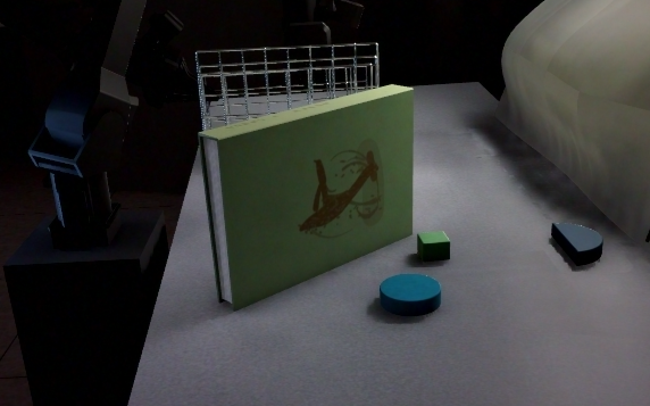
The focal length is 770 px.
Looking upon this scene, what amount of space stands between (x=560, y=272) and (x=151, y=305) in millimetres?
430

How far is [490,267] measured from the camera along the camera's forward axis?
728 mm

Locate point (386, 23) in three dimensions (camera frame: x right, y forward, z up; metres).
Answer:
(0.220, 2.726, 0.638)

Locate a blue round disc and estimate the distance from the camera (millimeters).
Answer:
(402,301), 643 millimeters

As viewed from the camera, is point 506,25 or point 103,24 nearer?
point 103,24

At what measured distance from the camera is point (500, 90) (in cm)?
271.1

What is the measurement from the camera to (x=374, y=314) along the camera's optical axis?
25.79 inches

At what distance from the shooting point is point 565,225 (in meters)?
0.774

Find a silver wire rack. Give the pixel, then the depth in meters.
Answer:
(205, 109), 1.075 meters

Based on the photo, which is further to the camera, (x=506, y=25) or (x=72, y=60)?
(x=506, y=25)

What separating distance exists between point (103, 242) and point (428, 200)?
371 mm

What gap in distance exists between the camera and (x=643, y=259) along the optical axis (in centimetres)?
72.8

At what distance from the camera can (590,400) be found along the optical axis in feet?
1.726

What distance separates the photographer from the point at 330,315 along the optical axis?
0.657 m

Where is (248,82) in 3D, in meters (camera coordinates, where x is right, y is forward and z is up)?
(-0.294, 2.948, 0.462)

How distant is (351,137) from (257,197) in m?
0.115

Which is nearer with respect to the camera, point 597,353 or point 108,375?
point 597,353

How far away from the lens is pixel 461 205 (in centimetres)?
88.5

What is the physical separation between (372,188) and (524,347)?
228 mm
